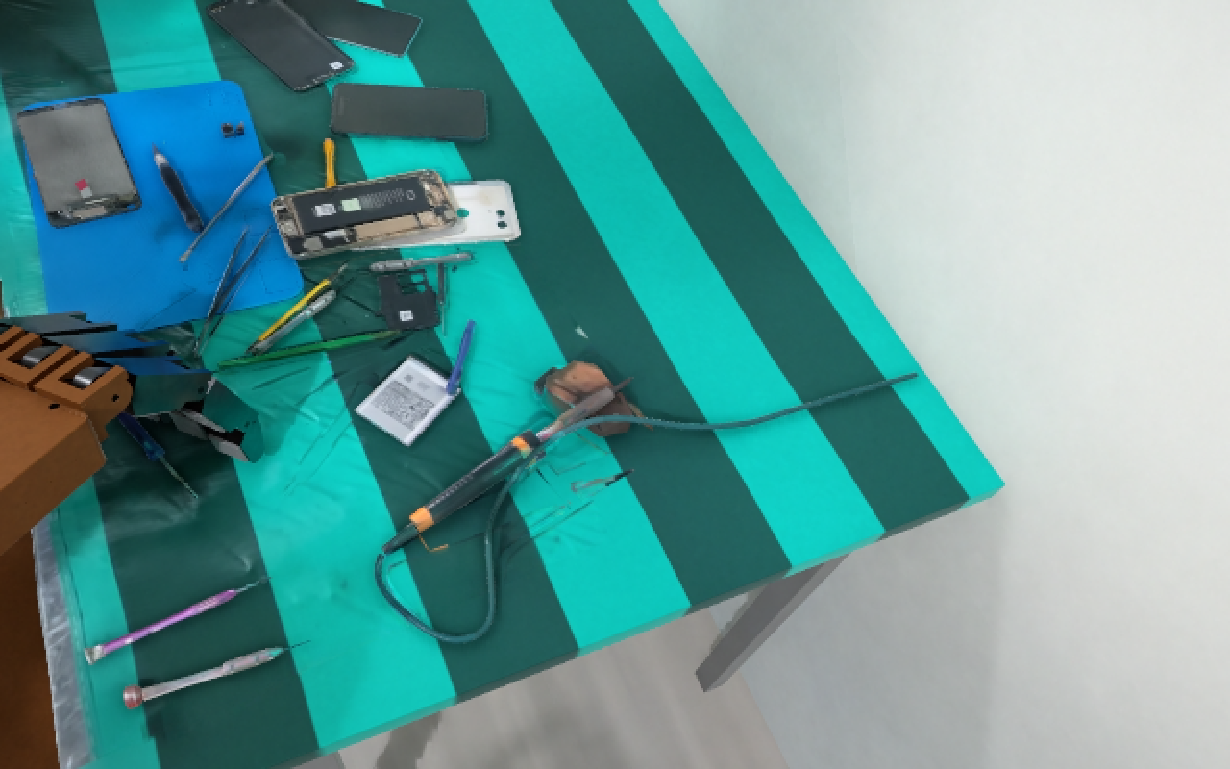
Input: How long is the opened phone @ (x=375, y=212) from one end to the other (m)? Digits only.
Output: 0.155
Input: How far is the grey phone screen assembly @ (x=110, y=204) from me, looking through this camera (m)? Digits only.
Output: 0.775
